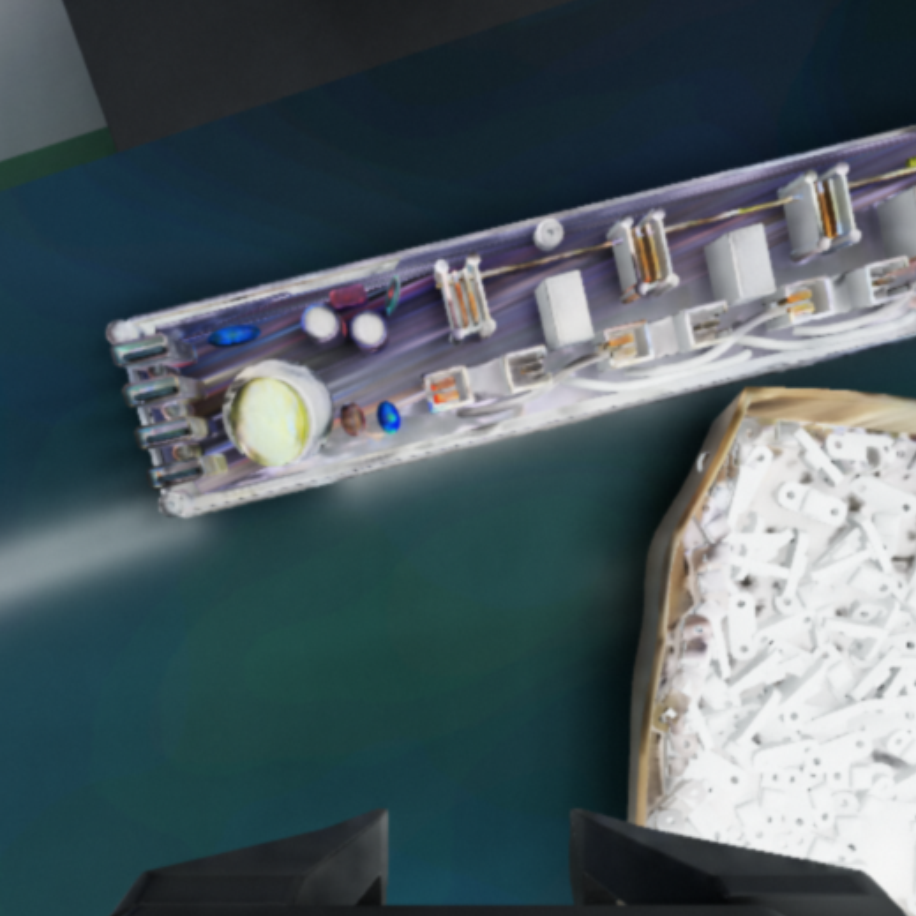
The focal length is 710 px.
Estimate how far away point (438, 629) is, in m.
0.233
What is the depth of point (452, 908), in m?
0.071
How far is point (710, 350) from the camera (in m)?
0.205
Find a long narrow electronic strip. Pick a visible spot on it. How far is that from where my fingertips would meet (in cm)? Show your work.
Where the fingertips would meet: pixel (478, 844), depth: about 14.7 cm
Long narrow electronic strip: pixel (359, 343), depth: about 19.2 cm
Forward = object depth - fingertip depth = 19.2 - 14.7 = 4.5 cm
Right of the fingertips: about -3.0 cm
Down from the fingertips: about -11.2 cm
Distance = sqrt(forward^2 + right^2 + down^2) = sqrt(4.5^2 + (-3.0)^2 + (-11.2)^2) = 12.4 cm
